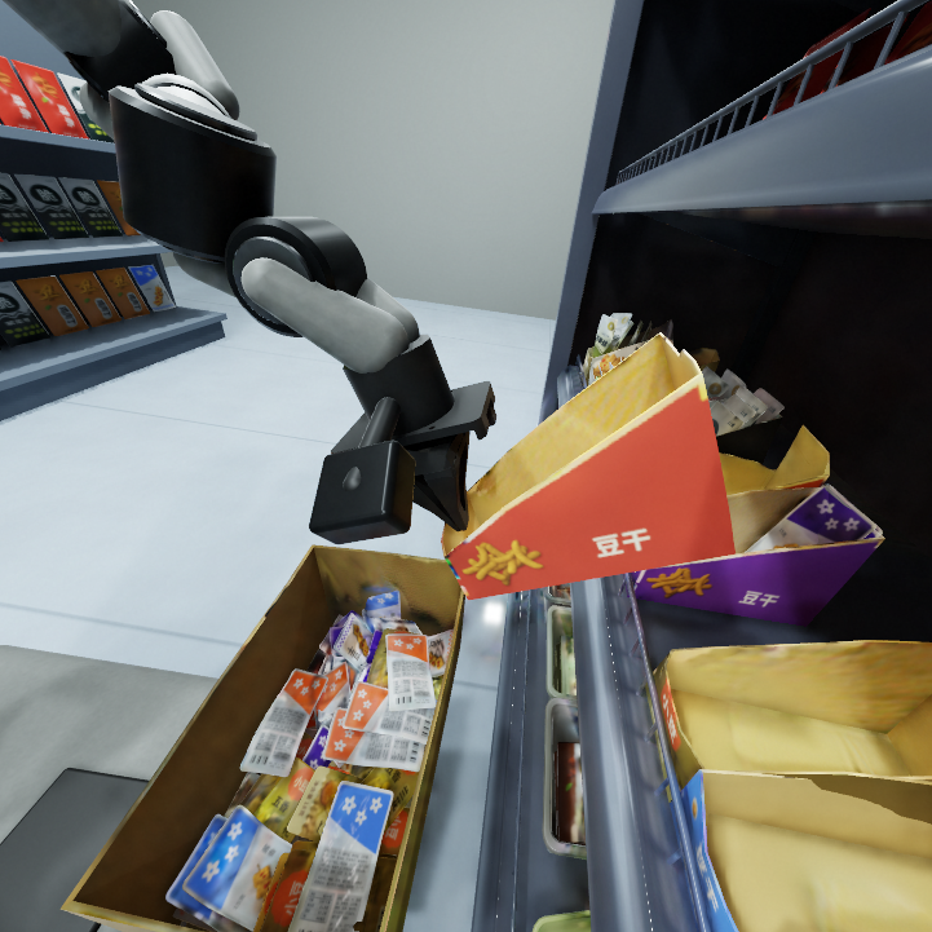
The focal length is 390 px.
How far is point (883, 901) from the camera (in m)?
0.22
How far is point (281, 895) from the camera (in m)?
0.38
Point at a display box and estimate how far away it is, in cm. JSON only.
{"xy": [836, 716], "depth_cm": 29.5}
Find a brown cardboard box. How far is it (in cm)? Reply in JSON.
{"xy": [343, 583], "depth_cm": 61.9}
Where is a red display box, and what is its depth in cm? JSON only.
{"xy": [630, 471], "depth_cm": 21.2}
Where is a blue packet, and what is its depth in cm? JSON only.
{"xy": [251, 851], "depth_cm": 39.7}
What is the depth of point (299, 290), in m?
0.19
